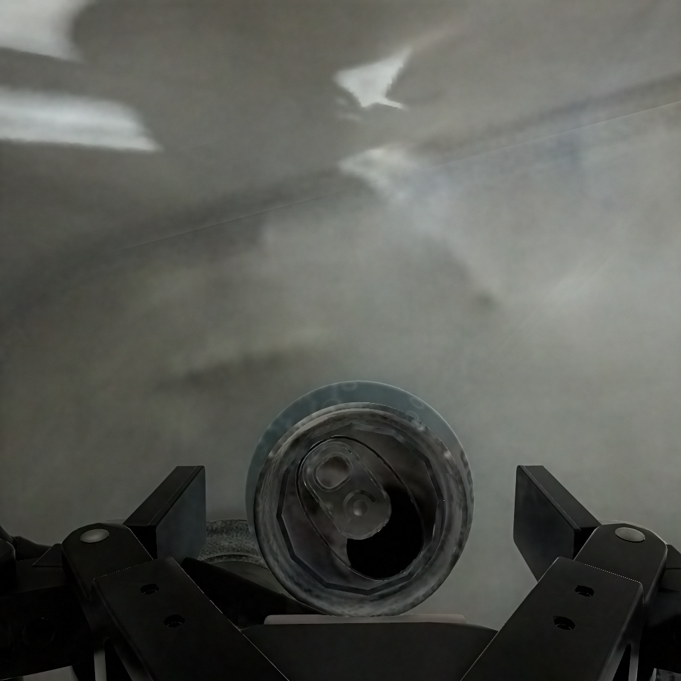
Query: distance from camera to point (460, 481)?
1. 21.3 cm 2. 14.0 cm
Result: 2. 14.0 cm
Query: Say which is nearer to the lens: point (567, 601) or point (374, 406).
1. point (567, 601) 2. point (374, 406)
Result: 1. point (567, 601)
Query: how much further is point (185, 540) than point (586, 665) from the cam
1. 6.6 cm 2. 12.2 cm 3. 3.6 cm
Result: 1. 6.6 cm
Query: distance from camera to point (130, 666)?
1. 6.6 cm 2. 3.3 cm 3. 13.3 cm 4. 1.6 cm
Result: 1. 6.6 cm
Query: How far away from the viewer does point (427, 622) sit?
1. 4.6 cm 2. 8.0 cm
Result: 2. 8.0 cm
